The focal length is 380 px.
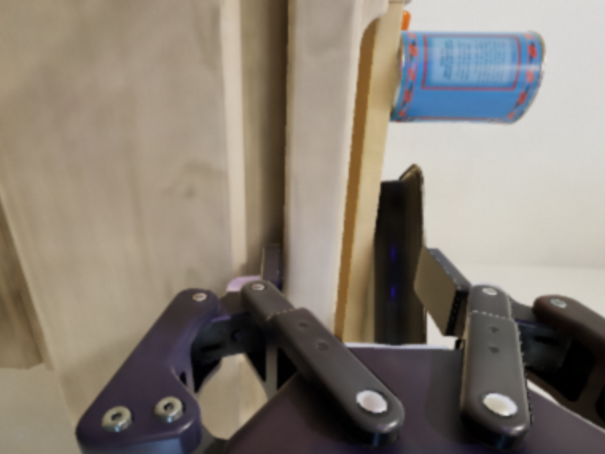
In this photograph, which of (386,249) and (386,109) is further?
(386,249)

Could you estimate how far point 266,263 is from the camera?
14.2 cm

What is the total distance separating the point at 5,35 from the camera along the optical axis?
124 mm

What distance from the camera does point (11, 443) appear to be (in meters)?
0.41

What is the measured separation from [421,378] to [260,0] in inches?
5.05

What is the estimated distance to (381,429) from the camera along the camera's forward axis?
66 millimetres

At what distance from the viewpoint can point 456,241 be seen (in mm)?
1011

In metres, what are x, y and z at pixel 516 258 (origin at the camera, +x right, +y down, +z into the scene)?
(0.559, 0.092, 1.032)

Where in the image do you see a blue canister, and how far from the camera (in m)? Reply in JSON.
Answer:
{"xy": [492, 70], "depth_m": 0.322}

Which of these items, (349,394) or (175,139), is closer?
(349,394)

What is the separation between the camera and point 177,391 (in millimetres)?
76

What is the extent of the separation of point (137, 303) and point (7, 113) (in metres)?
0.09

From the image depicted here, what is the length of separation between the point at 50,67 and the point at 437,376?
0.15m

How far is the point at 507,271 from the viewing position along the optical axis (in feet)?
3.24

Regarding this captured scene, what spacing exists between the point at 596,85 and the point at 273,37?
1.03m

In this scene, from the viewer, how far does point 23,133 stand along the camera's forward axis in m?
0.14

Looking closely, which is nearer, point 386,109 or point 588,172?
point 386,109

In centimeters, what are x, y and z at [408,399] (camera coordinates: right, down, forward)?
(2.3, 3.8, 8.1)
